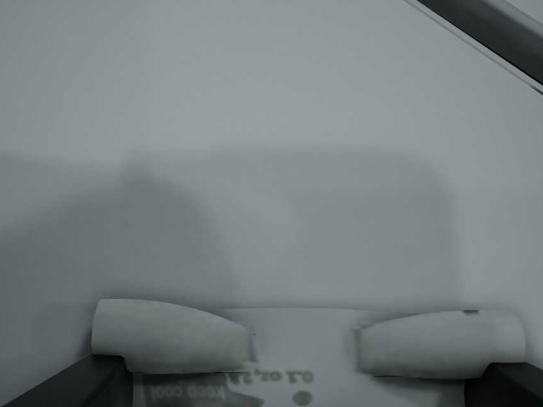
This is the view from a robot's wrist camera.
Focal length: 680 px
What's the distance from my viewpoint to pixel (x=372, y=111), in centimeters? Maybe 13.4 cm.
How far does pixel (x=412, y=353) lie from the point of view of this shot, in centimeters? Roughly 10.3 cm.
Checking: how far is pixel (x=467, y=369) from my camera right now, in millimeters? It's roughly 101 mm from the lens.
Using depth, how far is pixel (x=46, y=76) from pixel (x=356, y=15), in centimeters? Roughly 6.4 cm.
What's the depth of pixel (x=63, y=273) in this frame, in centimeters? Around 12.0 cm.
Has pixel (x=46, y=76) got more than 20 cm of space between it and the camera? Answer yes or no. No.
